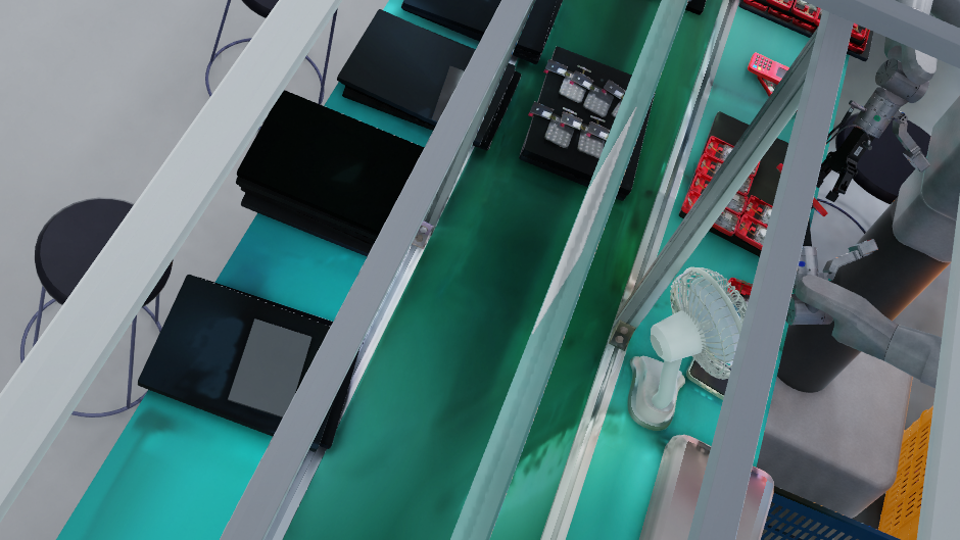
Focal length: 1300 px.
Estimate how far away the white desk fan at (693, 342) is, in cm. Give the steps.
Real size ≈ 33.4 cm
Opposite edges: (647, 428), (727, 281)
Size in pixels = √((727 - 647)² + (428 - 281)²) = 167 px
Distance = focal length · real size / size in pixels = 1300 · 33.4 / 167 = 260.0 cm
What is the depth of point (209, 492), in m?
2.283
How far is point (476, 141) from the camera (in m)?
2.852
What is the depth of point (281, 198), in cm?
262.9
